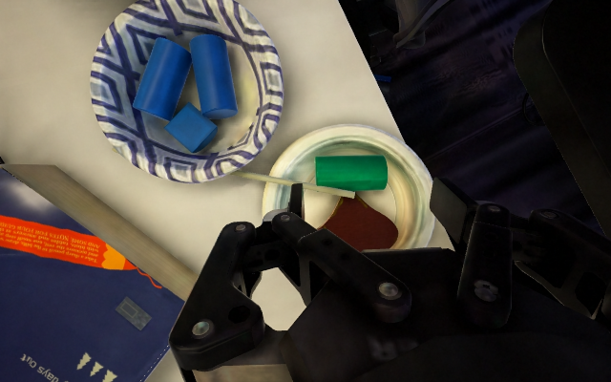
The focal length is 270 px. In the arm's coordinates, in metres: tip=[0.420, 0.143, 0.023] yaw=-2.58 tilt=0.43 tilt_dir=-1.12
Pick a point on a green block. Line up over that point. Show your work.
Green block: at (338, 172)
Going straight down, the gripper lands at: (347, 186)
Offset right in the picture: about -0.008 m
Offset up in the picture: about 0.012 m
Picture right, in the arm's axes = (cos(yaw), sin(yaw)) = (cos(-2.58), sin(-2.58)) = (-0.846, -0.533)
Picture up, in the arm's axes = (-sin(yaw), cos(yaw)) = (0.533, -0.846)
Move = offset right * picture right + offset up * picture up = -0.008 * (-0.846, -0.533) + 0.012 * (0.533, -0.846) = (0.013, -0.006) m
Goal = tip + move = (0.420, 0.143) + (0.013, -0.006) = (0.433, 0.137) m
Distance to move = sqrt(0.013^2 + (-0.006)^2) = 0.014 m
Lined up to begin with (within 0.02 m)? 0.014 < 0.02, so yes
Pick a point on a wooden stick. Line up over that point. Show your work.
Wooden stick: at (268, 180)
Going straight down, the gripper lands at: (347, 186)
Offset right in the picture: about -0.067 m
Offset up in the picture: about 0.009 m
Picture right, in the arm's axes = (cos(yaw), sin(yaw)) = (cos(-2.58), sin(-2.58)) = (-0.846, -0.533)
Picture up, in the arm's axes = (-sin(yaw), cos(yaw)) = (0.533, -0.846)
Move = offset right * picture right + offset up * picture up = -0.067 * (-0.846, -0.533) + 0.009 * (0.533, -0.846) = (0.061, 0.028) m
Goal = tip + move = (0.420, 0.143) + (0.061, 0.028) = (0.481, 0.171) m
Distance to move = sqrt(0.061^2 + 0.028^2) = 0.067 m
Lined up to begin with (within 0.02 m)? 0.067 >= 0.02, so no
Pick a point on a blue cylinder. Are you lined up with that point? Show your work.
Blue cylinder: at (157, 95)
Going straight down, the gripper lands at: (347, 186)
Offset right in the picture: about -0.151 m
Offset up in the picture: about 0.080 m
Picture right, in the arm's axes = (cos(yaw), sin(yaw)) = (cos(-2.58), sin(-2.58)) = (-0.846, -0.533)
Picture up, in the arm's axes = (-sin(yaw), cos(yaw)) = (0.533, -0.846)
Move = offset right * picture right + offset up * picture up = -0.151 * (-0.846, -0.533) + 0.080 * (0.533, -0.846) = (0.170, 0.013) m
Goal = tip + move = (0.420, 0.143) + (0.170, 0.013) = (0.590, 0.156) m
Distance to move = sqrt(0.170^2 + 0.013^2) = 0.170 m
Lined up (within 0.02 m)? 0.170 >= 0.02, so no
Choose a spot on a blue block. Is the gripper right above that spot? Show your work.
Blue block: at (217, 97)
Going straight down, the gripper lands at: (347, 186)
Offset right in the picture: about -0.104 m
Offset up in the picture: about 0.076 m
Picture right, in the arm's axes = (cos(yaw), sin(yaw)) = (cos(-2.58), sin(-2.58)) = (-0.846, -0.533)
Picture up, in the arm's axes = (-sin(yaw), cos(yaw)) = (0.533, -0.846)
Move = offset right * picture right + offset up * picture up = -0.104 * (-0.846, -0.533) + 0.076 * (0.533, -0.846) = (0.128, -0.009) m
Goal = tip + move = (0.420, 0.143) + (0.128, -0.009) = (0.548, 0.134) m
Distance to move = sqrt(0.128^2 + (-0.009)^2) = 0.128 m
Lined up (within 0.02 m)? 0.128 >= 0.02, so no
